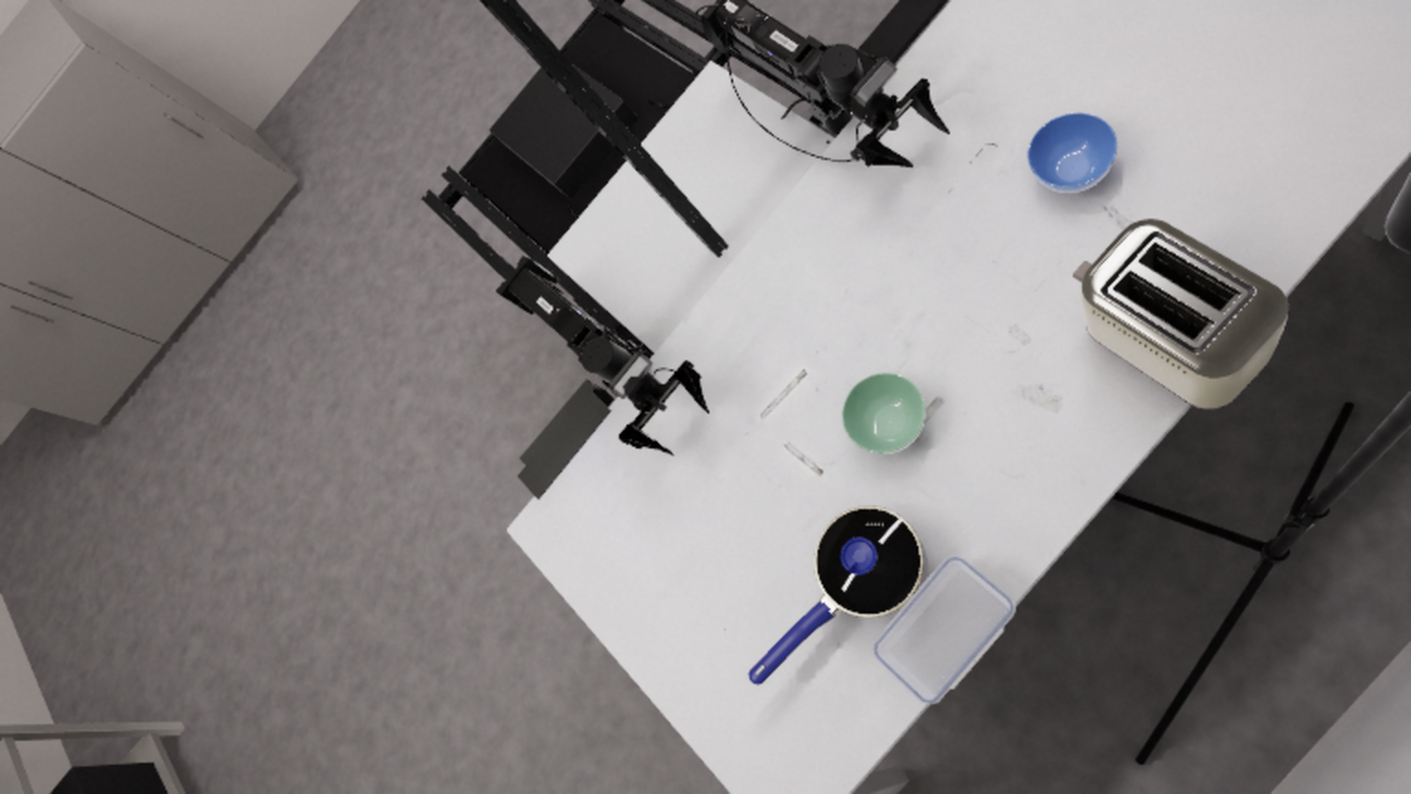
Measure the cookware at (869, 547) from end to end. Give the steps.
Physical span ~ 16.1 cm
Edges: (869, 505), (869, 617)
Apparent span = 617 - 505 = 112 px
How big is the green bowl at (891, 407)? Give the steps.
Physical span ~ 13.0 cm
Edges: (841, 413), (925, 413)
Apparent span = 925 - 841 = 84 px
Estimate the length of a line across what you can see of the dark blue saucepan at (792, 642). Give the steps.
Physical span ~ 16.5 cm
Edges: (752, 683), (832, 603)
Apparent span = sqrt((832 - 752)**2 + (683 - 603)**2) = 113 px
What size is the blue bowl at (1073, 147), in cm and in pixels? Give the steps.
Physical span ~ 13.6 cm
Edges: (1041, 182), (1103, 120)
Apparent span = sqrt((1103 - 1041)**2 + (182 - 120)**2) = 88 px
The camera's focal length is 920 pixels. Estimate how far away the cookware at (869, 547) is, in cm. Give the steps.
Distance = focal length * physical span / apparent span = 920 * 16.1 / 112 = 132.3 cm
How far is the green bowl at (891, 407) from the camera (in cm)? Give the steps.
Distance = focal length * physical span / apparent span = 920 * 13.0 / 84 = 142.4 cm
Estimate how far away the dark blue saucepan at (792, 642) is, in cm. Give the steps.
Distance = focal length * physical span / apparent span = 920 * 16.5 / 113 = 134.3 cm
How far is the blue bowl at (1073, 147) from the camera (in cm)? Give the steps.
Distance = focal length * physical span / apparent span = 920 * 13.6 / 88 = 142.2 cm
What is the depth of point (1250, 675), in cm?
182.1
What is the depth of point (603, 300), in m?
1.849
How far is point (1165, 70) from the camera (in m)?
1.472
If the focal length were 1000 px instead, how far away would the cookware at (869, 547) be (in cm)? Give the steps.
Distance = focal length * physical span / apparent span = 1000 * 16.1 / 112 = 143.8 cm
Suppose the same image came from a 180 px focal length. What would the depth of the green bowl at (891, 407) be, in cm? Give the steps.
Distance = focal length * physical span / apparent span = 180 * 13.0 / 84 = 27.9 cm
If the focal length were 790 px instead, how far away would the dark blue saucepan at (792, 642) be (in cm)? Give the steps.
Distance = focal length * physical span / apparent span = 790 * 16.5 / 113 = 115.4 cm
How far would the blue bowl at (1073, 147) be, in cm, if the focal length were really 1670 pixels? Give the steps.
Distance = focal length * physical span / apparent span = 1670 * 13.6 / 88 = 258.1 cm
